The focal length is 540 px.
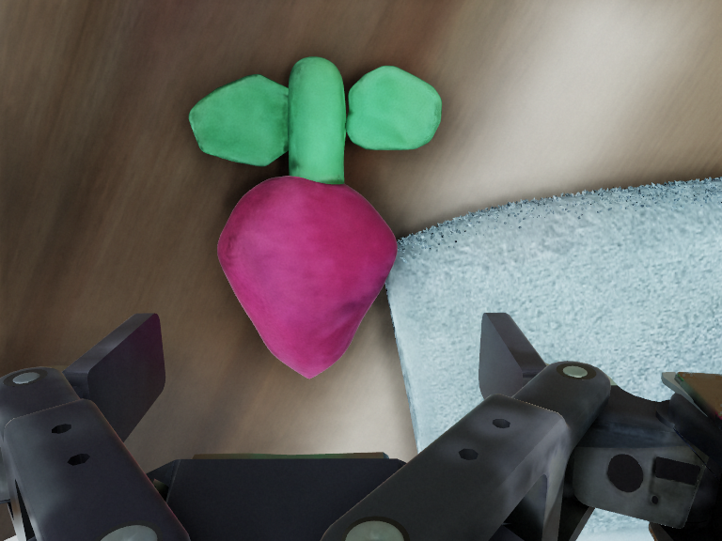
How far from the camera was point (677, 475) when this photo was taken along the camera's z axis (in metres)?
0.09

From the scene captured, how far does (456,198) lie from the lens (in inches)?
8.33

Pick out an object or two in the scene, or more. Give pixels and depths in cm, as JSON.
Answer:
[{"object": "pink plush radish", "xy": [306, 313], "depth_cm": 18.1}]

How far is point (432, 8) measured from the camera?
192mm

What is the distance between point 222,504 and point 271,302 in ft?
0.38

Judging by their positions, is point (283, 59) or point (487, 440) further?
point (283, 59)

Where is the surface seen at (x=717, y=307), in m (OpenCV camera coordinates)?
(0.133, 0.014, 0.200)

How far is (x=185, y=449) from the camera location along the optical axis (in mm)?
242

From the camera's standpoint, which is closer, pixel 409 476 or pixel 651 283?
pixel 409 476

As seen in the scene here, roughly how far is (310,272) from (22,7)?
0.14 m

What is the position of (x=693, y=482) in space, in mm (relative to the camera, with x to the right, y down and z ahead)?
(54, 35, 88)

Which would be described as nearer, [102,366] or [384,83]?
[102,366]

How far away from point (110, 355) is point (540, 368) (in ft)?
0.29

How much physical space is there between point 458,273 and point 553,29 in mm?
95

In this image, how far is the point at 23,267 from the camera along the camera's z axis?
21.8cm

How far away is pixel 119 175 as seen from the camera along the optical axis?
0.21m

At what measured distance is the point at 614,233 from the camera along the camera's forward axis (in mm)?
192

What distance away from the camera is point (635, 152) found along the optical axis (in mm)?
207
